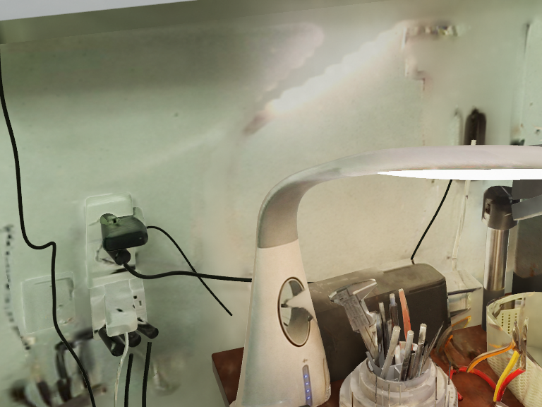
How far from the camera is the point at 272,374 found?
105.5cm

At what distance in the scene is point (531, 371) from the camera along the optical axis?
1037 millimetres

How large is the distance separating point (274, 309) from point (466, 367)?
1.148ft

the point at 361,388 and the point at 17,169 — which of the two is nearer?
the point at 17,169

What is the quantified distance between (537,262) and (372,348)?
403 millimetres

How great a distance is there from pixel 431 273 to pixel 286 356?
1.023 ft

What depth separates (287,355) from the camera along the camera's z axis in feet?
3.450

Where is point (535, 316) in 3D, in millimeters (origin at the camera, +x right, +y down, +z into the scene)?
(425, 181, 1195)

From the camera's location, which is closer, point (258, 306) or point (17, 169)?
point (17, 169)

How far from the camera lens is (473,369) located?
3.796 ft

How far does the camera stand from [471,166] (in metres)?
0.794

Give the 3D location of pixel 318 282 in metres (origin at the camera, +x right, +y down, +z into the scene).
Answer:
(0.078, 0.130, 1.202)

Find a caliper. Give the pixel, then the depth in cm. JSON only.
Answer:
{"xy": [353, 301], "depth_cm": 99.1}

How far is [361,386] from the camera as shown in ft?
3.440

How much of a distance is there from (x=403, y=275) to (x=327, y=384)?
230mm

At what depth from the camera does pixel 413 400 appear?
1010 millimetres

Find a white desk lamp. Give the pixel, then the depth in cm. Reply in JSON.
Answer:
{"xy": [291, 333], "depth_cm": 104.2}

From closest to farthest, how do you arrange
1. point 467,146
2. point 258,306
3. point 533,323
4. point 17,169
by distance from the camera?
point 467,146 < point 17,169 < point 258,306 < point 533,323

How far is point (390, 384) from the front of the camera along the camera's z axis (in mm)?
1011
